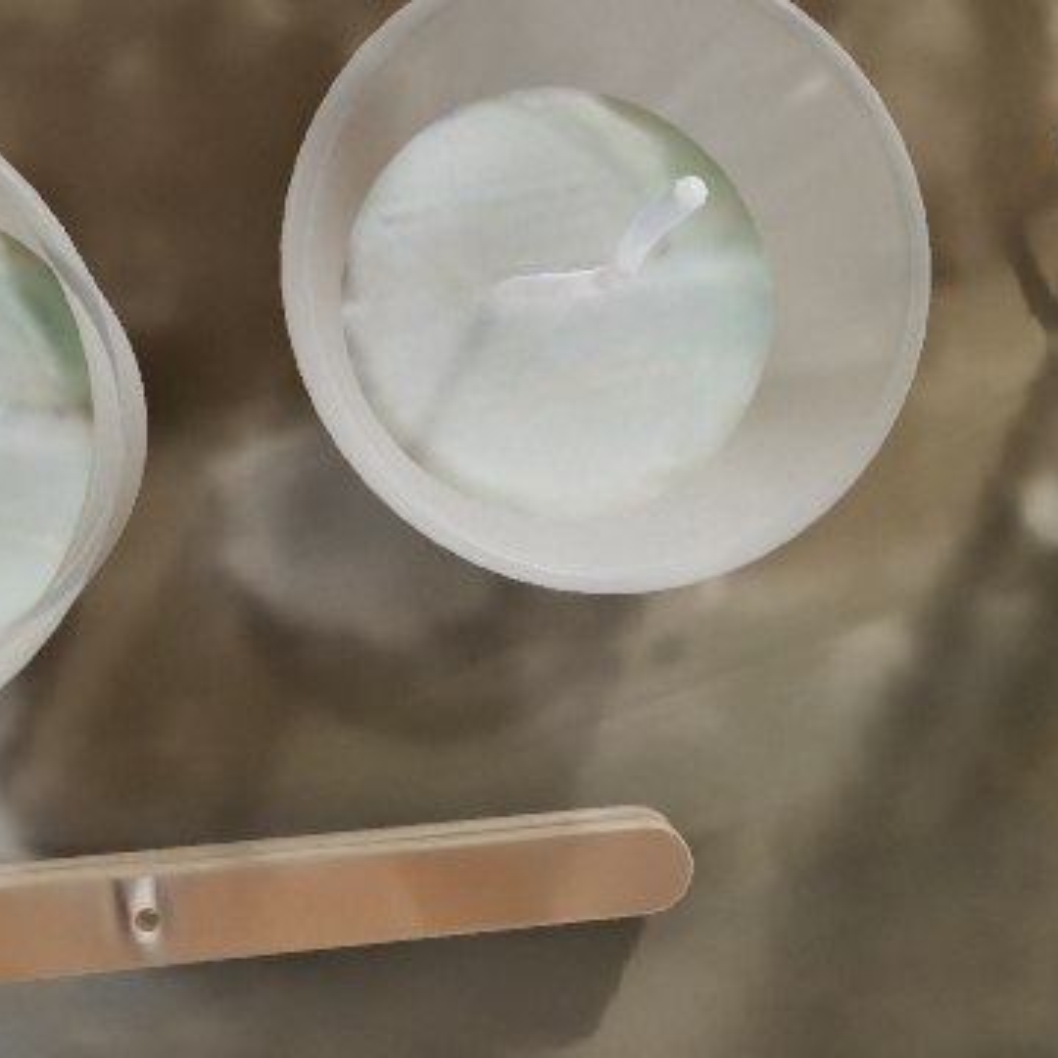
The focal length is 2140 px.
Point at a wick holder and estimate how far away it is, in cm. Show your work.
Position in the image: (365, 883)
Endpoints: (286, 855), (296, 951)
Apparent span = sqrt((296 - 286)^2 + (951 - 855)^2) = 97 px
True span ≈ 1.1 cm
Distance = focal length * true span / apparent span = 2140 * 1.1 / 97 = 24.3 cm
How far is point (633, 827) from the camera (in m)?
0.244
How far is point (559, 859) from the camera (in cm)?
24.2
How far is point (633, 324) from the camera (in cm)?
23.6
